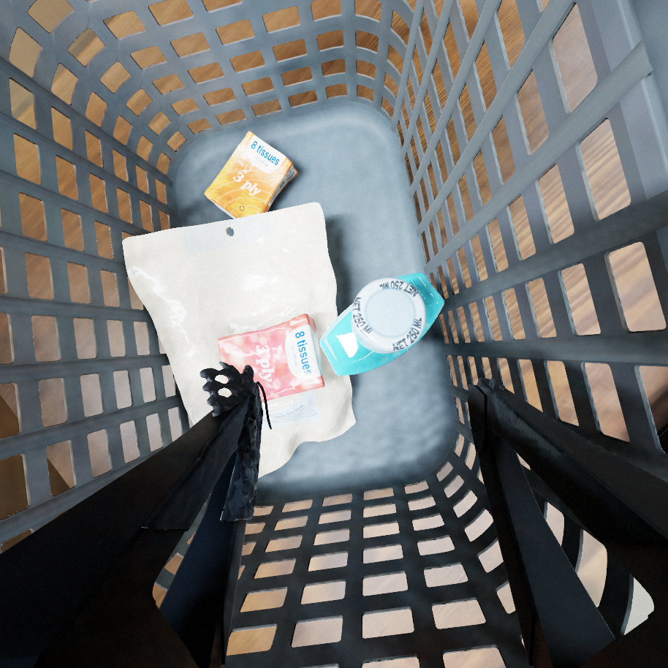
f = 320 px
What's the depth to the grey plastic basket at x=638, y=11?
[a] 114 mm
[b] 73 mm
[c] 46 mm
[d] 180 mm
[b] 73 mm
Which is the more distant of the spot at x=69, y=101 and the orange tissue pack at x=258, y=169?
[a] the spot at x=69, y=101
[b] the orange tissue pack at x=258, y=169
[a] the spot at x=69, y=101
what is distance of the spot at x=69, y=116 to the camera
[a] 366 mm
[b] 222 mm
[b] 222 mm
